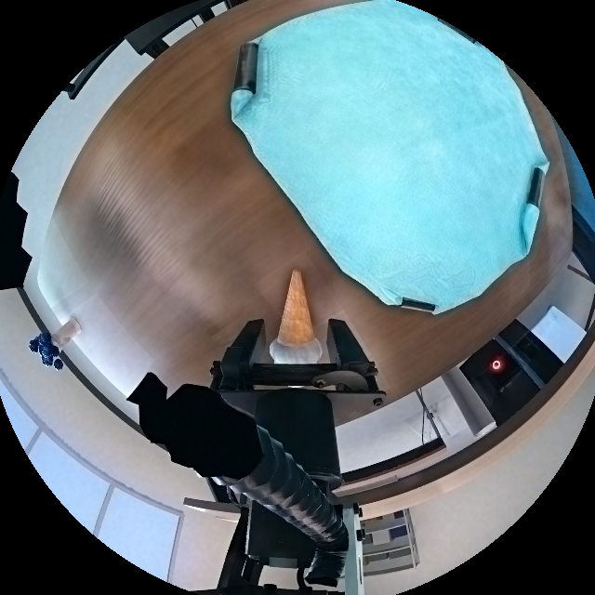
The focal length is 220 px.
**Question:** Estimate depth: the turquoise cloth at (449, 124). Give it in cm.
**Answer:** Roughly 10.4 centimeters from the viewpoint.

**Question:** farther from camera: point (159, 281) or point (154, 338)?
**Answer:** I'd go with point (154, 338).

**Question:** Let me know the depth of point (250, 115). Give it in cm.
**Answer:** Roughly 11.1 centimeters.

